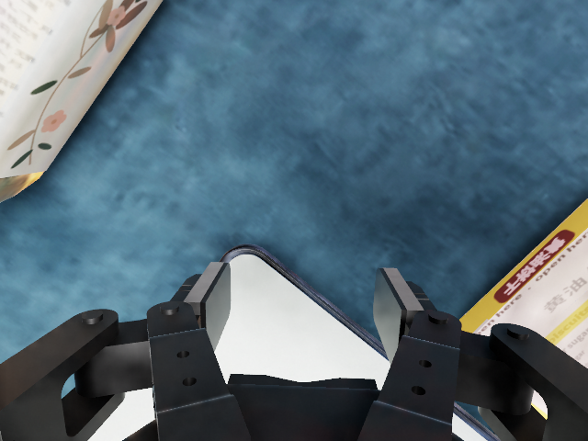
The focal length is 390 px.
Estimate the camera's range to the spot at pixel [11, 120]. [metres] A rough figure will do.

roughly 0.14 meters

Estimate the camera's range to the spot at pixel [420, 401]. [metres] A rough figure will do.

roughly 0.07 meters

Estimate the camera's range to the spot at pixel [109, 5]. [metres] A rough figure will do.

roughly 0.14 meters

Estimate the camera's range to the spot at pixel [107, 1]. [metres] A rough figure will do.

roughly 0.14 meters

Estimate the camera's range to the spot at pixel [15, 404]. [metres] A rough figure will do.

roughly 0.07 meters

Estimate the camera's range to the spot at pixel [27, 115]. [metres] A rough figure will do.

roughly 0.14 meters

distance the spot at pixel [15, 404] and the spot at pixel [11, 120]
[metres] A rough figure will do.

roughly 0.11 meters

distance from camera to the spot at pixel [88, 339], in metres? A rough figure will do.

roughly 0.09 meters

